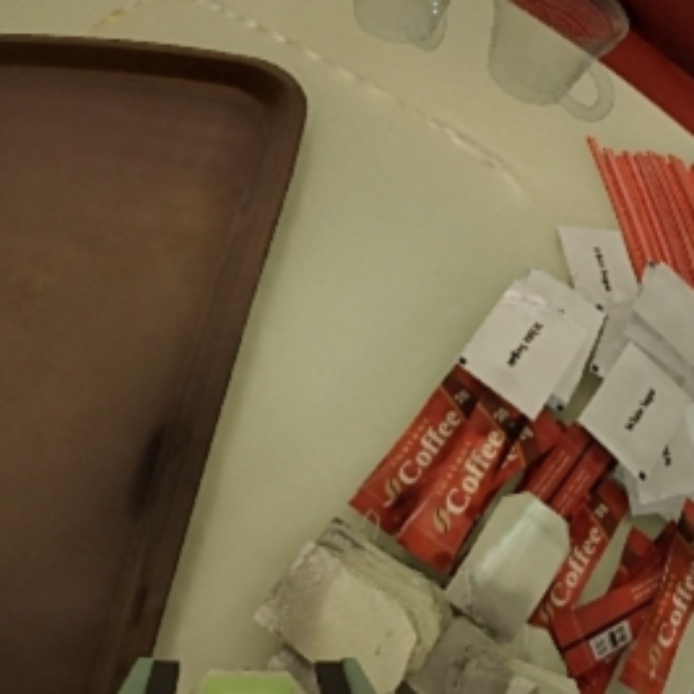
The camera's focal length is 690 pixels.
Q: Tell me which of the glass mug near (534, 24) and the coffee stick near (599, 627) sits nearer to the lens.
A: The coffee stick
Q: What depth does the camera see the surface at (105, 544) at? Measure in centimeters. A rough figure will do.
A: Approximately 28 centimeters
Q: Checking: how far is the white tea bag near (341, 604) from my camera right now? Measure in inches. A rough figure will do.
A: Approximately 10 inches
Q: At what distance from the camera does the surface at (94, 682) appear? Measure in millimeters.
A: Approximately 252 millimeters
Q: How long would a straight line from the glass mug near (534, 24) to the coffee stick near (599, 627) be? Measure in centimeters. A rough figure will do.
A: Approximately 32 centimeters
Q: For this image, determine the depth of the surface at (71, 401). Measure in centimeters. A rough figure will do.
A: Approximately 31 centimeters
